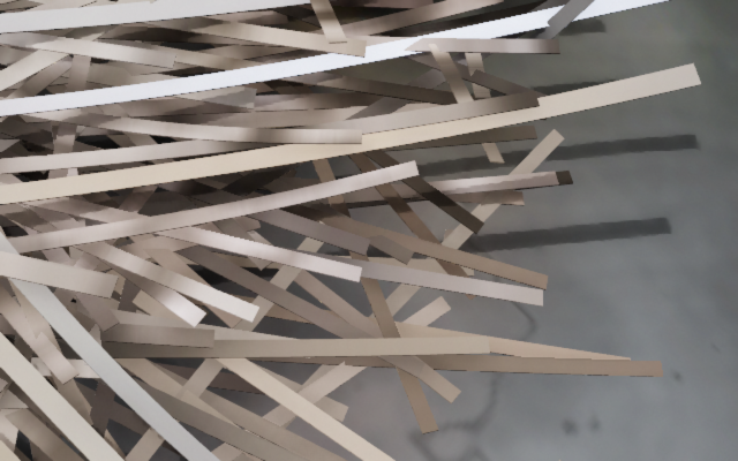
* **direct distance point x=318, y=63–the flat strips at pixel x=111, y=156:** 0.096 meters
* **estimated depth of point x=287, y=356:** 0.453 meters
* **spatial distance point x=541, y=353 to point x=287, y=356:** 0.122 meters
